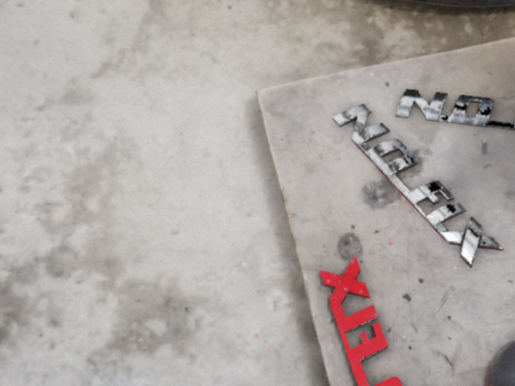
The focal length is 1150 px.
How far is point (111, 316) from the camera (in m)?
1.095
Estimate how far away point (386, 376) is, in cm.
100.1
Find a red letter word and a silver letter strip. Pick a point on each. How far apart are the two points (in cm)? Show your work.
Red letter word: at (356, 355), depth ≈ 100.7 cm
Silver letter strip: at (343, 118), depth ≈ 116.1 cm
Gap across the image ≈ 20.9 cm
Depth gap = 116.1 − 100.7 = 15.4 cm
Straight-line distance = √(gap across the image² + depth gap²) = √(20.9² + 15.4²) = 26.0 cm
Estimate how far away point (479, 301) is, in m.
1.038
